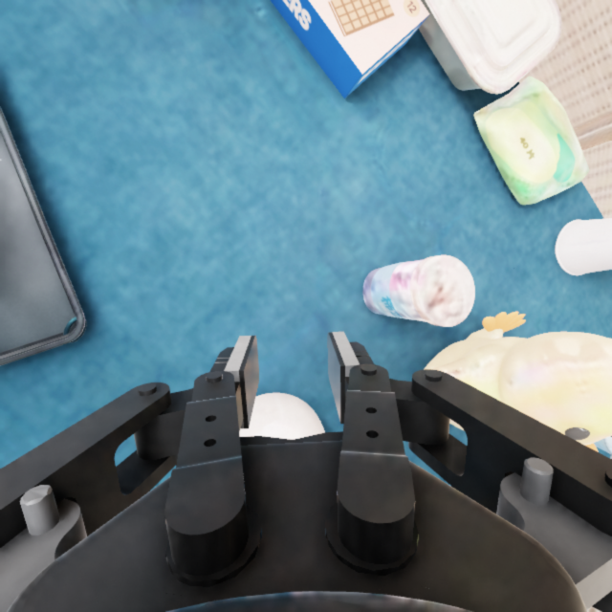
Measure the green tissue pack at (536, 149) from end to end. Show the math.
Physical size ≈ 13.1 cm
Edge pixels: (507, 93), (559, 192)
Apparent size = √((559 − 507)² + (192 − 93)²) = 112 px
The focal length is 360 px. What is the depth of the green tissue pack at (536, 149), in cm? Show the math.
Distance = focal length × physical size / apparent size = 360 × 13.1 / 112 = 42.1 cm
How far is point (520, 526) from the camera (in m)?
0.07
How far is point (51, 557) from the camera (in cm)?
6.4
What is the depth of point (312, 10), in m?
0.32
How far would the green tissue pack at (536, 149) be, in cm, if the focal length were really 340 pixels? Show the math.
Distance = focal length × physical size / apparent size = 340 × 13.1 / 112 = 39.8 cm
